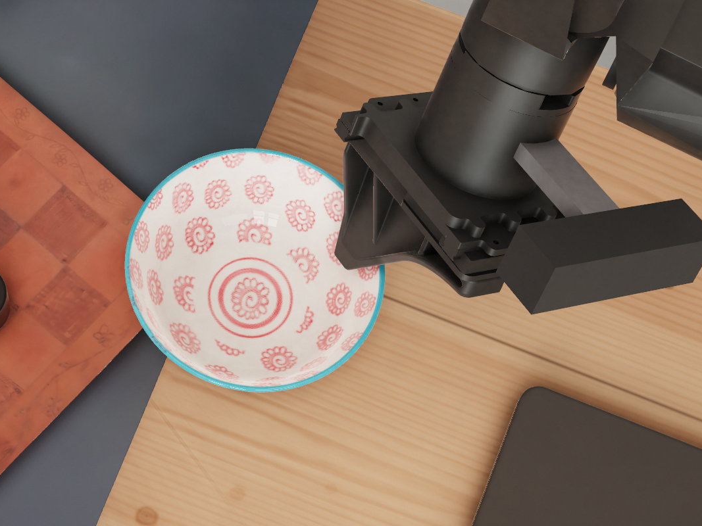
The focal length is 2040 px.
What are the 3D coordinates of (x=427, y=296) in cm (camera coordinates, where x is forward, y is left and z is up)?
(99.8, -3.8, -1.7)

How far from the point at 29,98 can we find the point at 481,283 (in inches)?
11.06

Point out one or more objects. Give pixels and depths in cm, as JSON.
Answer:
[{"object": "white bowl", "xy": [256, 263], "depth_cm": 98.3}]

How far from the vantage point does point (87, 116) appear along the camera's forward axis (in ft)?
3.324

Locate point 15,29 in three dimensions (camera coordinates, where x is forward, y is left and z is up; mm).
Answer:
(1026, 169, 118)

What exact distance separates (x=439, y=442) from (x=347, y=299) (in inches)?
3.25

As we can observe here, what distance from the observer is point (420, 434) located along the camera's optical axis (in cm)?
97.5

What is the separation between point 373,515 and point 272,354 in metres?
0.089

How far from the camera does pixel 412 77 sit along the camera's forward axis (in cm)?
103.7

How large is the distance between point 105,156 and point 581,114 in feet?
0.791

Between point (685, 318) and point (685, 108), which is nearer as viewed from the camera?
point (685, 108)

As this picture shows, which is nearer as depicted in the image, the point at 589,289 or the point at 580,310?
the point at 589,289

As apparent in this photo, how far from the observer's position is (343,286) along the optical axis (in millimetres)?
967

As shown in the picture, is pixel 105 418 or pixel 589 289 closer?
pixel 589 289

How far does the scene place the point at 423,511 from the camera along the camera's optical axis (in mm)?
962

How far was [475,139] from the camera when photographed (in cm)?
84.3

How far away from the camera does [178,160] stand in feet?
3.312

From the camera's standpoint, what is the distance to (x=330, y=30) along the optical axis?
1.042m
